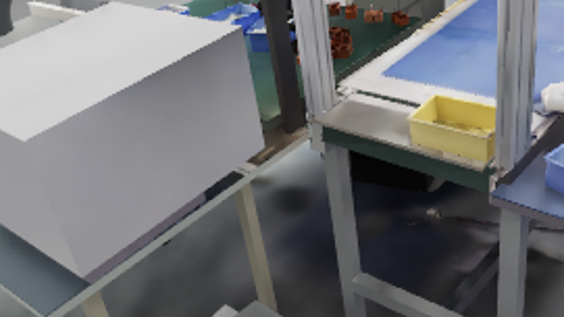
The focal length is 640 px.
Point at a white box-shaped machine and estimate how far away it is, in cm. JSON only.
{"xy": [119, 90], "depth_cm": 96.3}
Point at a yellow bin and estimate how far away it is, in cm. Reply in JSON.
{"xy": [463, 126], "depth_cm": 125.5}
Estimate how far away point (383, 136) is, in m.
1.271
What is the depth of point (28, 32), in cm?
136.2
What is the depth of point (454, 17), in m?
1.690
